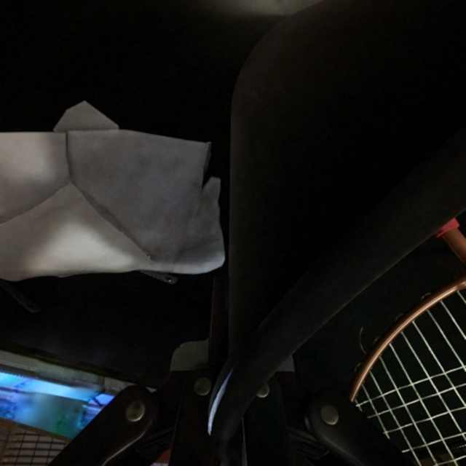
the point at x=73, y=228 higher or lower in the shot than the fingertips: Higher.
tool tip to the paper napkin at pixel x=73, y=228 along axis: 19.3 centimeters.
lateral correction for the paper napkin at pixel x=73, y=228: Left.
